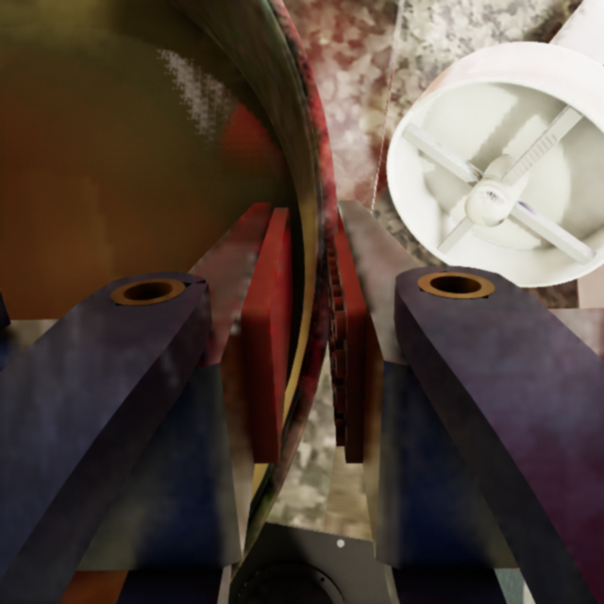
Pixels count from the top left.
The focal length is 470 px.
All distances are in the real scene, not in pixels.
Determine the distance from the spot at [111, 416] to the spot at [330, 208]. 5.9 centimetres.
Determine the distance from the spot at [71, 183] to the spot at [110, 217]. 1.4 centimetres.
Determine the distance from the spot at [447, 225] to the spot at [251, 561]. 71.6 centimetres.
how far away is the spot at [111, 416] from the camera in this shot 2.3 centimetres.
Quick one: the spot at [447, 225] or the spot at [110, 217], which is farther out from the camera? The spot at [447, 225].
Say how much deeper the spot at [251, 561] sits than the spot at [330, 208]. 71.3 centimetres.
Tell me how far into the scene the spot at [72, 180] sits, measured from the camera. 11.7 centimetres.
What distance separates the spot at [71, 183] from the camera? 11.7 centimetres.
